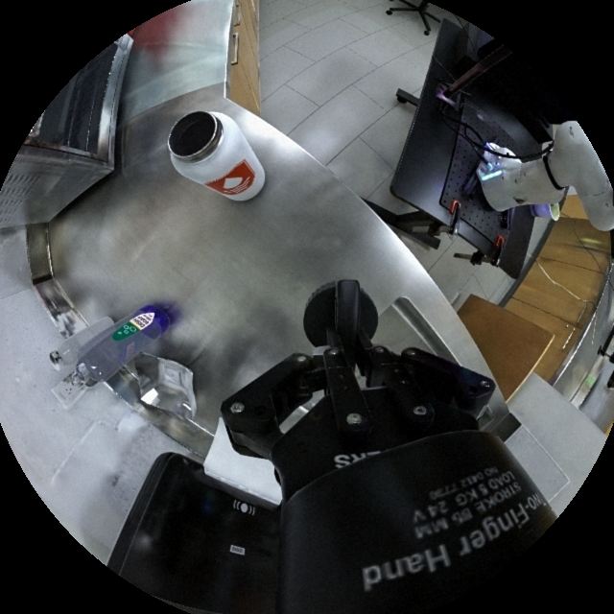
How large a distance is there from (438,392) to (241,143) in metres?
0.300

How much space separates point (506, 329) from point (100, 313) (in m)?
1.697

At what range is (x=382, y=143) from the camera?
1.064 metres

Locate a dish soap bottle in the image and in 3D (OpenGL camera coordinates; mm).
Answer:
(123, 340), at (-331, -60, -310)

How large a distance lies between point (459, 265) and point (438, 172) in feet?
3.527

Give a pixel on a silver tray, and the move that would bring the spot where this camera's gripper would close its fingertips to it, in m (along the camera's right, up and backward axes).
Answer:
(175,385), offset (-0.391, -0.191, -0.351)

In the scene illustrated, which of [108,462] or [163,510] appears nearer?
[163,510]

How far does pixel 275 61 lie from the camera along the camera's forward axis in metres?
0.847

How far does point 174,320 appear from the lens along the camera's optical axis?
0.468 metres

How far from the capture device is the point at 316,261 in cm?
43.7

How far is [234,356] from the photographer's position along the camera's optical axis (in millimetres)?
497

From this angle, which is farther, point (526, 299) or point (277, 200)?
point (526, 299)

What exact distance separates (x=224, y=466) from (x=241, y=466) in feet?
0.129

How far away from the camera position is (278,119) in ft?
3.312

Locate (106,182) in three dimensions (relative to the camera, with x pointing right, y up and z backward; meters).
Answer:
(-0.511, 0.318, -0.352)

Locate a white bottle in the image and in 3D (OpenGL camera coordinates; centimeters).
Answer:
(220, 147), at (-9.2, 16.8, -18.5)

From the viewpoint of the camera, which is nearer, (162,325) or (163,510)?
(163,510)

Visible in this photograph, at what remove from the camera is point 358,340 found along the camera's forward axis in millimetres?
149

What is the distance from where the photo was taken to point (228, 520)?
0.245m

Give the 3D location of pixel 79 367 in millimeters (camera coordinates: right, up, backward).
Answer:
(-350, -94, -211)
